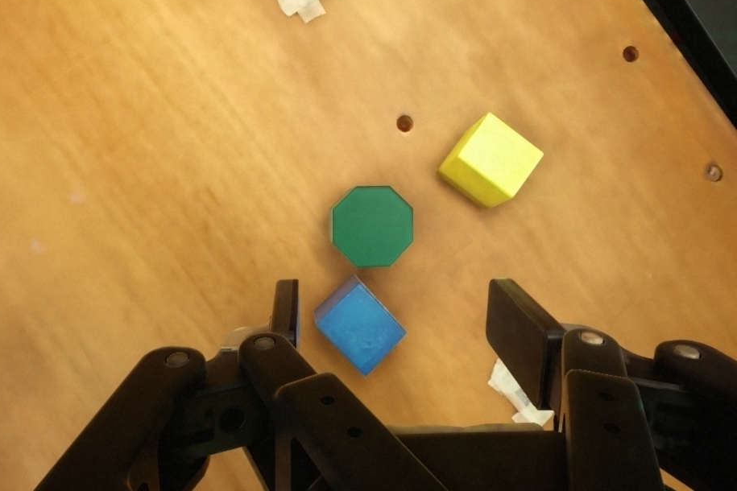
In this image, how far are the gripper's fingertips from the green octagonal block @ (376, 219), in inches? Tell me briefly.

Looks like 2.8 inches.

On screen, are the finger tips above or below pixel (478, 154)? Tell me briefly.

In the image, the finger tips are below pixel (478, 154).

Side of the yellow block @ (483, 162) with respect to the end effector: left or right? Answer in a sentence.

I'd say right.

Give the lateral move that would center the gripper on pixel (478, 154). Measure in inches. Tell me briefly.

Estimate: 2.2 inches right.

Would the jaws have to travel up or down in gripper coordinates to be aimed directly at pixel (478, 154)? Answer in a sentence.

Move the gripper up.

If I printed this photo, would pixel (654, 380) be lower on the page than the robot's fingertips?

Yes.

